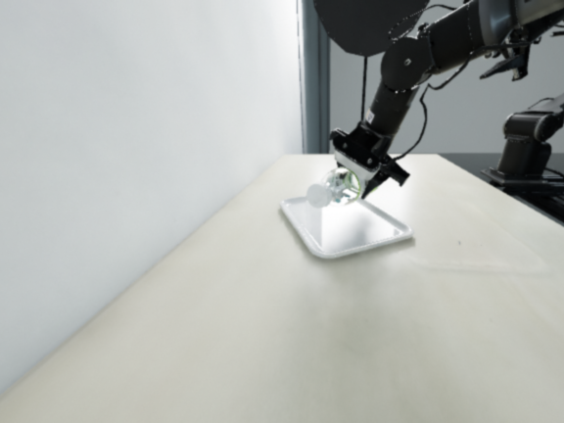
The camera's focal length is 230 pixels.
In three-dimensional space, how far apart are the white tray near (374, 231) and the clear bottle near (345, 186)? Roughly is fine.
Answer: 11 cm
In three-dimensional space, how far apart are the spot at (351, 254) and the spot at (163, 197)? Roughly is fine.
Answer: 32 cm
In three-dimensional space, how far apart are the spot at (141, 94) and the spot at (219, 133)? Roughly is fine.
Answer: 21 cm
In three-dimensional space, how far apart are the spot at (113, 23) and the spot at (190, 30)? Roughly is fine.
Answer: 18 cm
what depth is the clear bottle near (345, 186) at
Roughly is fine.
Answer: 37 cm
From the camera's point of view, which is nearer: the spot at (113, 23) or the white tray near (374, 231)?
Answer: the spot at (113, 23)
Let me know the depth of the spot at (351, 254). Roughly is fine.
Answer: 36 cm
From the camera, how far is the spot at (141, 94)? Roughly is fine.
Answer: 37 cm
